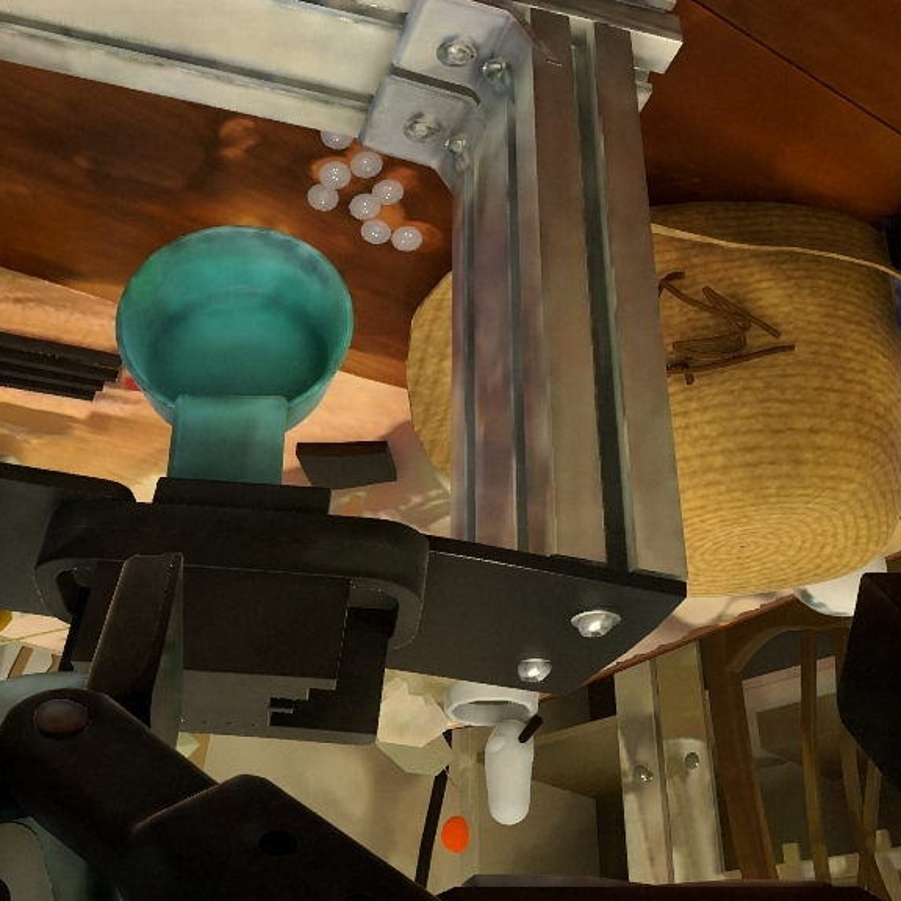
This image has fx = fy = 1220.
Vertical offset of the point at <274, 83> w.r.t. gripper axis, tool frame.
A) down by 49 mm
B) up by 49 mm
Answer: B)
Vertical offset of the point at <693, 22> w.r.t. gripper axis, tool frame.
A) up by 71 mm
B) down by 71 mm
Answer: A)
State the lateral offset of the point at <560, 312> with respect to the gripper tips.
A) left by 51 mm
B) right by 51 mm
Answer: B)
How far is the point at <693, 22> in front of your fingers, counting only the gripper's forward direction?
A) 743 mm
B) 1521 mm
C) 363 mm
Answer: C)
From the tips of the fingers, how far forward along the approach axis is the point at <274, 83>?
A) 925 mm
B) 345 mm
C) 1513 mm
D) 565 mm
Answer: B)
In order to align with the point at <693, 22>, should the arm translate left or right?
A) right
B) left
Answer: A)
